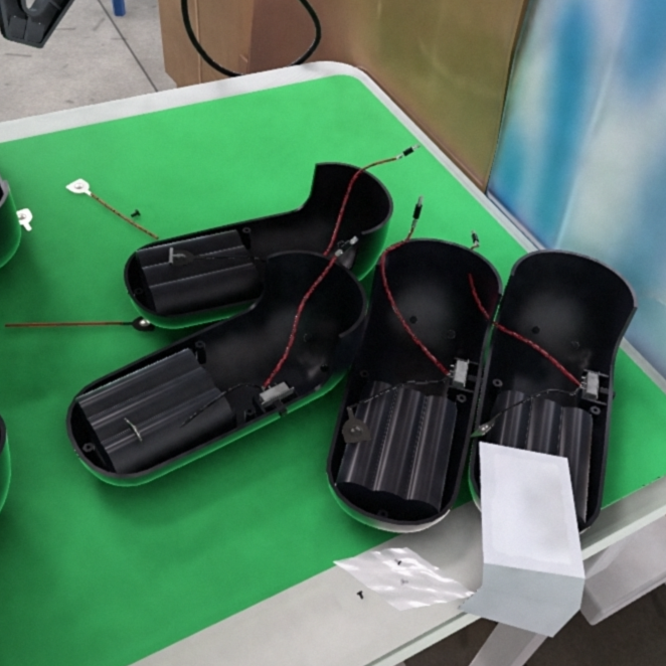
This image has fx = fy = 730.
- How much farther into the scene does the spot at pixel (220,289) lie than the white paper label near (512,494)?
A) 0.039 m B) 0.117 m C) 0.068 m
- C
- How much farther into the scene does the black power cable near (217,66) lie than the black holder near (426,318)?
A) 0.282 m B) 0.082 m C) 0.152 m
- C
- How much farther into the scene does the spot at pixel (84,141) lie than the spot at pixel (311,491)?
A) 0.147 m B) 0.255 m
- A
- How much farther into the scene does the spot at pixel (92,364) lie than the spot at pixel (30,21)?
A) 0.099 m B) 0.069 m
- A
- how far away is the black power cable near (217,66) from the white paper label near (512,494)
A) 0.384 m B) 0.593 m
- A
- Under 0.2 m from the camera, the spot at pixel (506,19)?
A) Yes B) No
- B
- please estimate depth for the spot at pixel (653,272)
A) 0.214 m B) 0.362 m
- B
